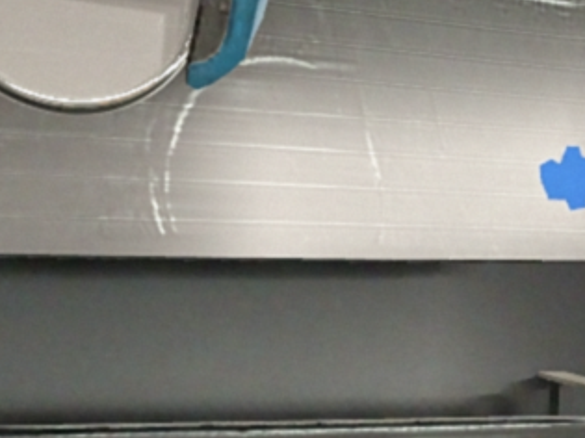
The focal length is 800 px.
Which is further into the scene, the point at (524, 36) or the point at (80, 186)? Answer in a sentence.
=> Of the point at (524, 36) and the point at (80, 186), the one with the larger depth is the point at (524, 36).
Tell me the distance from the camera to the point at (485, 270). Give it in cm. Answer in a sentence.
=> The scene depth at the point at (485, 270) is 53.4 cm.
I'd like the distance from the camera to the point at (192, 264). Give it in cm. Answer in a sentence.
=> From the lens, the point at (192, 264) is about 48.1 cm away.
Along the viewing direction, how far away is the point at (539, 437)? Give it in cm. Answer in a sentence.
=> Looking through the camera, the point at (539, 437) is about 36.9 cm away.
